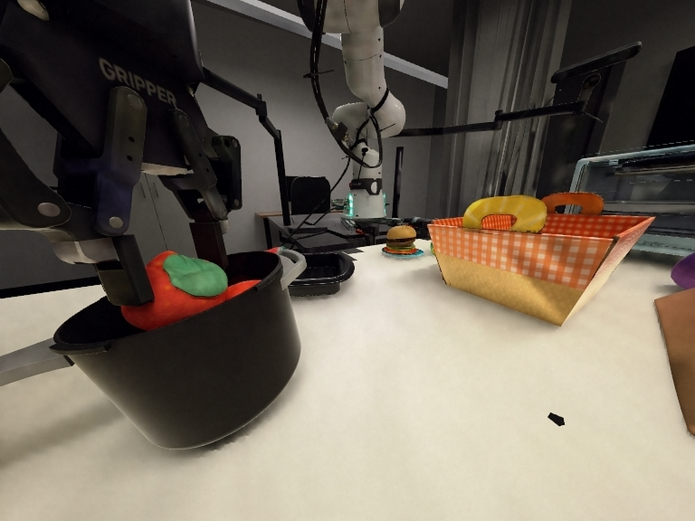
How far from the camera would you say the black pot at (181, 399) is?
A: 15.6 cm
B: 9.8 cm
C: 24.7 cm
Answer: B: 9.8 cm
the red checkered basket at (507, 239) vs the surface at (119, 156), which is further away
A: the red checkered basket at (507, 239)
B: the surface at (119, 156)
Answer: A: the red checkered basket at (507, 239)
Determine whether the toy burger at (404, 241) is positioned at a distance of less than 90 cm from the camera.
A: No
B: Yes
Answer: B: Yes
What's the camera's distance to the surface at (120, 186)?
A: 9.5 cm
B: 18.9 cm
Answer: A: 9.5 cm
What's the range from the camera to the surface at (343, 248)?
A: 30.8 cm
B: 60.0 cm
Answer: B: 60.0 cm
